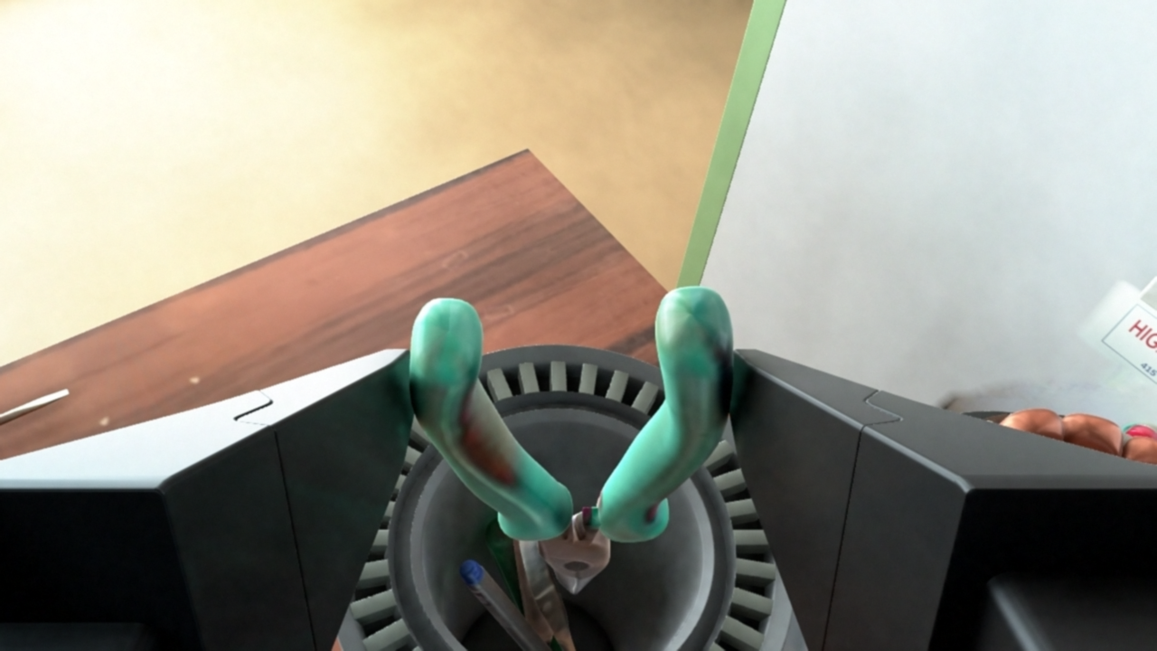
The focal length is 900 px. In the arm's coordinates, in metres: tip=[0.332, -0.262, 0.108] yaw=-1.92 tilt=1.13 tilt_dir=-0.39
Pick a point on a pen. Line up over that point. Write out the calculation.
Pen: at (472, 568)
Where the gripper would land: (556, 518)
Error right in the image ~ -0.021 m
Error up in the image ~ 0.039 m, after correcting for the viewing angle (in raw pixels, the point is below the landing spot)
Image right, in the arm's axes = (cos(yaw), sin(yaw)) = (cos(-1.92), sin(-1.92)) = (-0.342, -0.940)
Image up, in the arm's axes = (-sin(yaw), cos(yaw)) = (0.940, -0.342)
Move = error right * image right + error up * image up = -0.021 * (-0.342, -0.940) + 0.039 * (0.940, -0.342) = (0.044, 0.006) m
Goal = tip + move = (0.332, -0.262) + (0.044, 0.006) = (0.376, -0.256) m
Length of the move = sqrt(0.044**2 + 0.006**2) = 0.044 m
Lined up to begin with (within 0.02 m)? 0.044 >= 0.02, so no
